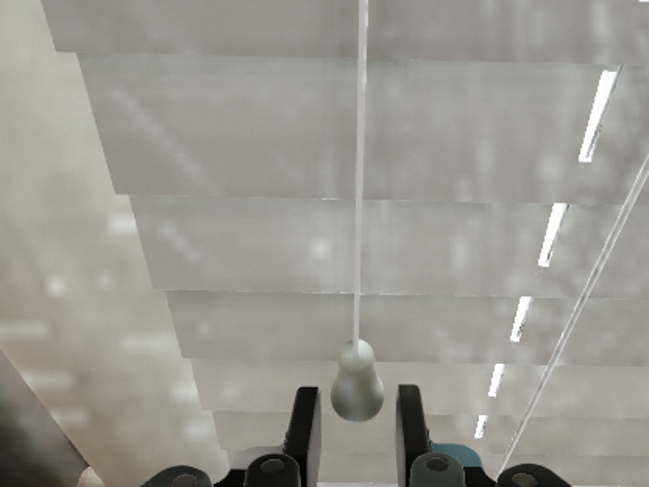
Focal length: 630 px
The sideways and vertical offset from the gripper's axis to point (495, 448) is 61 millimeters right and 69 millimeters down.
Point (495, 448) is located 129 millimeters from the end effector's fingertips.
